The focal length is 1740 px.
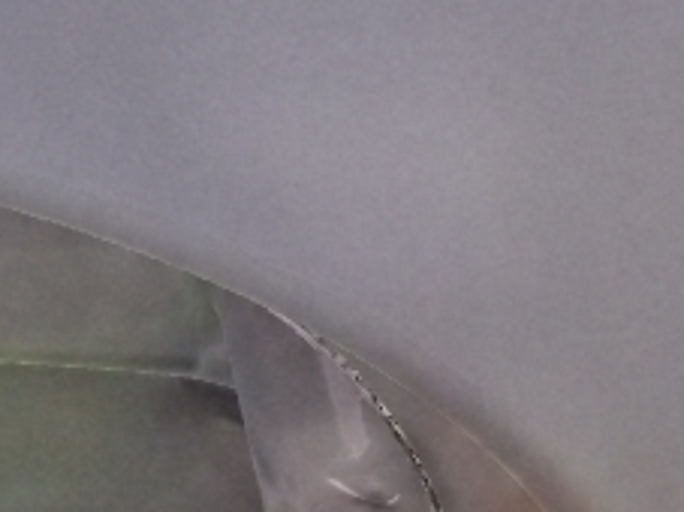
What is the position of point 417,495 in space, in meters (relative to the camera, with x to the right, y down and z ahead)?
(0.011, 0.034, 0.247)

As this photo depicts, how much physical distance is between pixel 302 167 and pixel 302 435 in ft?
0.420

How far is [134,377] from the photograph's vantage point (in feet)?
1.066

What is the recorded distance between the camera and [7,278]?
283 mm

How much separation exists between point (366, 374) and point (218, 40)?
8.0 centimetres

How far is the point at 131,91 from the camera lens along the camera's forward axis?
124 mm

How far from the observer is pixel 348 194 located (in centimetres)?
13.4

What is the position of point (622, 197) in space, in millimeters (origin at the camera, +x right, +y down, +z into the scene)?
(22, -5, 139)

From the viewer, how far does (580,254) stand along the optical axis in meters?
0.142

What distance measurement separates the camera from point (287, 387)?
26.1 cm

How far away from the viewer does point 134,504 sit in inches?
13.74

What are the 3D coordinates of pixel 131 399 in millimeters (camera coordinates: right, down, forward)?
(-40, 27, 329)

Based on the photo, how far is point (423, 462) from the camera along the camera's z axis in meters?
0.210

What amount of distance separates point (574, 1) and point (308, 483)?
0.138m

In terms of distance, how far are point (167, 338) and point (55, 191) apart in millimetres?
169

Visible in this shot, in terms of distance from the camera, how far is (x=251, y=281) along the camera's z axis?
0.459 ft
